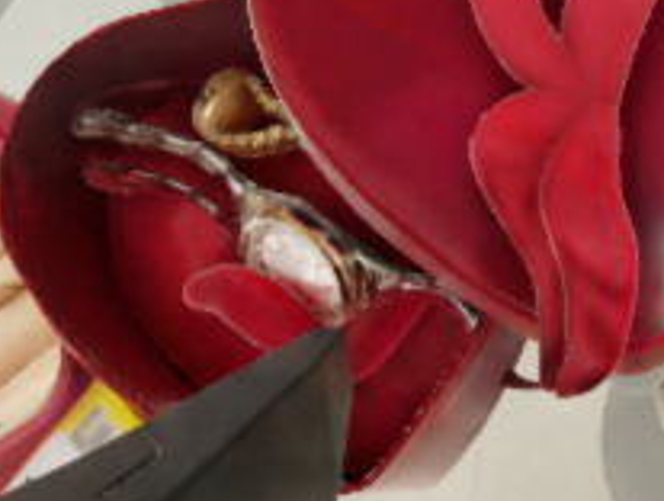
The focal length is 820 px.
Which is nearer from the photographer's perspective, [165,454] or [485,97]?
[165,454]

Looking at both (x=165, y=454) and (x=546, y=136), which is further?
(x=546, y=136)

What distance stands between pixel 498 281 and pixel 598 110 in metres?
0.036

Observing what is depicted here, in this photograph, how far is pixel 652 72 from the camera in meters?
0.153

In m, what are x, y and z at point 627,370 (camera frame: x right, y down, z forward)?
(0.057, 0.023, 0.150)

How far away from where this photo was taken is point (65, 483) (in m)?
0.069

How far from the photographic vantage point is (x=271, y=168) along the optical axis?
0.227 metres

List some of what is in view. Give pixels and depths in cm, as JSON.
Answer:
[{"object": "red heart-shaped lid", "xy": [614, 104], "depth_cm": 14.3}, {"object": "watch", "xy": [267, 223], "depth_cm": 19.6}]

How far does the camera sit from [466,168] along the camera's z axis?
6.13 inches

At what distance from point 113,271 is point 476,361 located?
12.0cm

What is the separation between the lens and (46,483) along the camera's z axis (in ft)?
0.227

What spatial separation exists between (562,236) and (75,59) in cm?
13.8

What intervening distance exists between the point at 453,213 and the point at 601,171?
3.0 cm

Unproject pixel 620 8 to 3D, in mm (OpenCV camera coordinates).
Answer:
(54, -45, 144)

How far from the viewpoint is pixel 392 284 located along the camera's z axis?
0.629 feet

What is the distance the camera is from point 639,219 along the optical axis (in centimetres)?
14.5

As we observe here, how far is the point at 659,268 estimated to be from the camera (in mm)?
142
